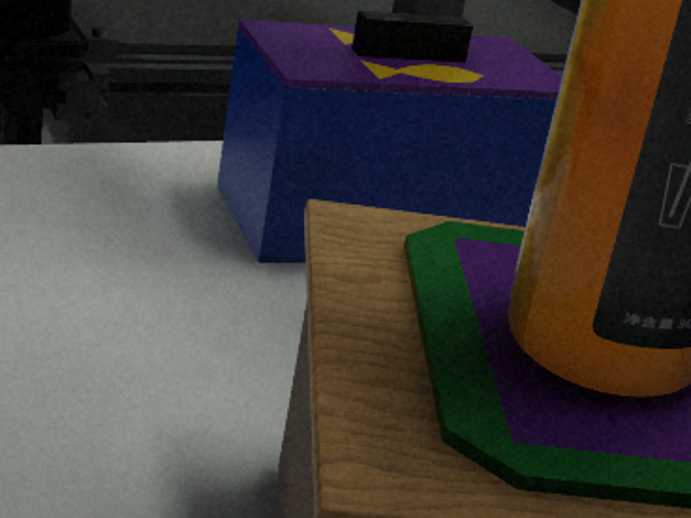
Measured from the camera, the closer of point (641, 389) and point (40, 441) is point (641, 389).
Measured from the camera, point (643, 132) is 27.5 cm away.
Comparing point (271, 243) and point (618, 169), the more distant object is point (271, 243).
